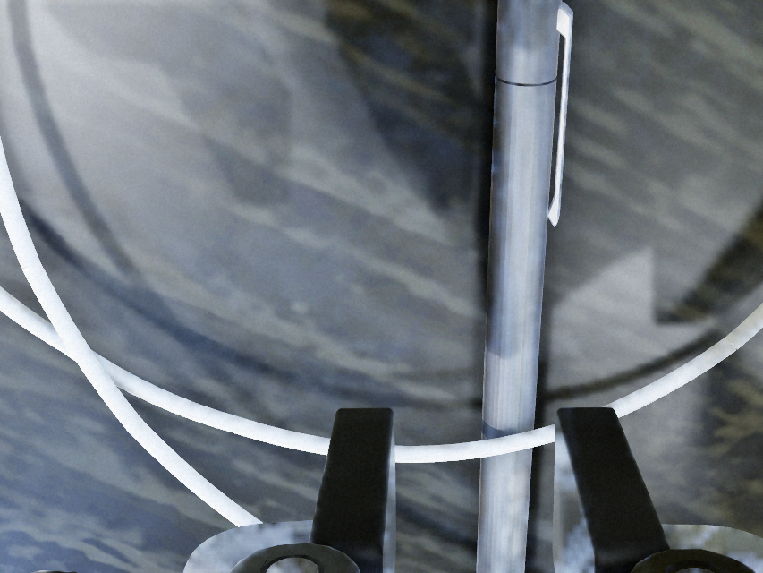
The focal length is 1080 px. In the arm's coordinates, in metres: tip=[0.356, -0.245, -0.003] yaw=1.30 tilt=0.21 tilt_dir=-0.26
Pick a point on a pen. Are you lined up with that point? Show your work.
Pen: pixel (521, 245)
Spot straight below the gripper: (466, 309)
Error right in the image ≈ 0.007 m
Error up in the image ≈ 0.016 m
Image right, in the arm's axes = (cos(yaw), sin(yaw)) = (cos(1.30), sin(1.30)) = (0.267, 0.964)
Image up, in the arm's axes = (-sin(yaw), cos(yaw)) = (-0.964, 0.267)
Move = error right × image right + error up × image up = 0.007 × (0.267, 0.964) + 0.016 × (-0.964, 0.267) = (-0.014, 0.011) m
Goal = tip + move = (0.356, -0.245) + (-0.014, 0.011) = (0.342, -0.234) m
Distance to move = √((-0.014)² + 0.011²) = 0.018 m
Lined up (within 0.02 m)? 0.018 < 0.02, so yes
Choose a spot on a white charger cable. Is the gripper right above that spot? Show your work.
White charger cable: pixel (64, 325)
Spot straight below the gripper: (466, 309)
Error right in the image ≈ -0.061 m
Error up in the image ≈ 0.006 m
Image right, in the arm's axes = (cos(yaw), sin(yaw)) = (cos(1.30), sin(1.30)) = (0.267, 0.964)
Image up, in the arm's axes = (-sin(yaw), cos(yaw)) = (-0.964, 0.267)
Move = error right × image right + error up × image up = -0.061 × (0.267, 0.964) + 0.006 × (-0.964, 0.267) = (-0.022, -0.057) m
Goal = tip + move = (0.356, -0.245) + (-0.022, -0.057) = (0.334, -0.302) m
Distance to move = √((-0.022)² + (-0.057)²) = 0.061 m
Lined up (within 0.02 m)? 0.061 ≥ 0.02, so no
